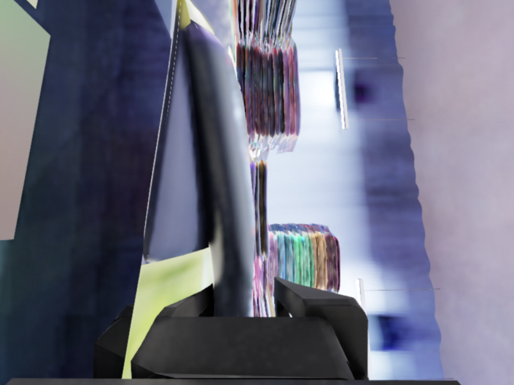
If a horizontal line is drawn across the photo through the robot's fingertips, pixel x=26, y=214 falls above it.
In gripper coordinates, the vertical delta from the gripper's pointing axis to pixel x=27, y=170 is 2.4 inches up.
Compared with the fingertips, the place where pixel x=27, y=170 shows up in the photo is higher.
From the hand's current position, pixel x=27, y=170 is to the left.
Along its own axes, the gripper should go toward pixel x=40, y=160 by 11.8 inches left and 2.9 inches up.
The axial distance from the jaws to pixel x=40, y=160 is 8.2 inches.
